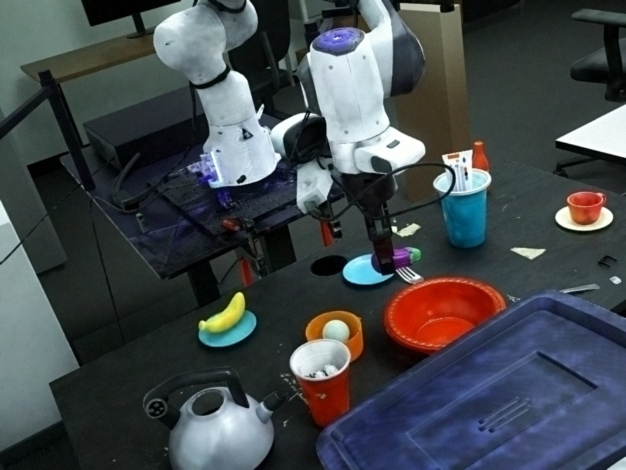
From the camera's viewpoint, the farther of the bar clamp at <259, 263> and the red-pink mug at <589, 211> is the bar clamp.
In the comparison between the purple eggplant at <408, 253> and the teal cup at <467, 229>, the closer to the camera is the purple eggplant.
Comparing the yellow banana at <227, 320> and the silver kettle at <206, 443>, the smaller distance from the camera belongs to the silver kettle.
